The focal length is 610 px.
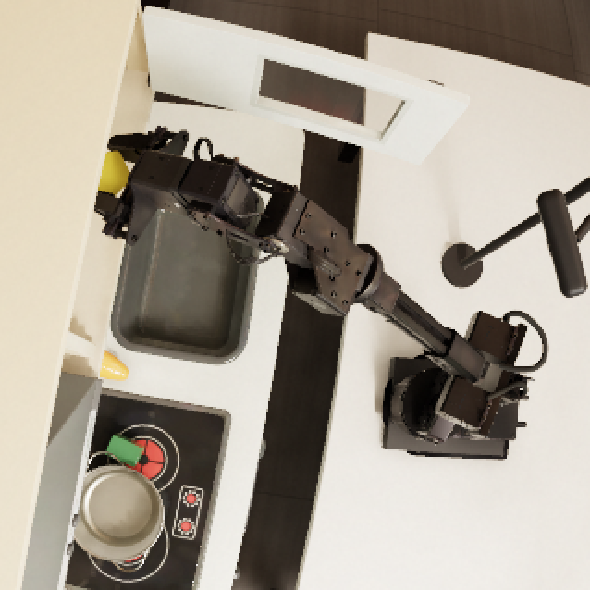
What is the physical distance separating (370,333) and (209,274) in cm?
26.2

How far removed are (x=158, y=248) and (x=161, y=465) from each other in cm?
30.5

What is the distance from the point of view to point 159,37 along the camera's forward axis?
46.5 centimetres

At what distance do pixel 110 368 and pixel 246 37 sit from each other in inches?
17.74

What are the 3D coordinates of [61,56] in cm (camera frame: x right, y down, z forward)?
(-16.7, -18.0, 40.9)

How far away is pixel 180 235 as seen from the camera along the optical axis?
863 mm

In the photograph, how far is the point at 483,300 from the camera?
3.170 ft

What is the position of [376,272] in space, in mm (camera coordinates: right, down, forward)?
(58, -15, 434)

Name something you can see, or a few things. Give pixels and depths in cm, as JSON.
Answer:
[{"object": "silver pot", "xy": [135, 524], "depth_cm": 72.6}, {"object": "white door", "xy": [418, 119], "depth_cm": 50.6}]

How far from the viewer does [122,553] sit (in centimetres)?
68.4

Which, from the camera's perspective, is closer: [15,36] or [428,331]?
[15,36]

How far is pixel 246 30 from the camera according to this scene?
1.464ft

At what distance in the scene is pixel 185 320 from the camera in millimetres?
842

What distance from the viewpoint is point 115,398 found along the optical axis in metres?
0.75

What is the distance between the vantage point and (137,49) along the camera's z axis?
51.8cm

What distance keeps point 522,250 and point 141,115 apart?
69.4 centimetres
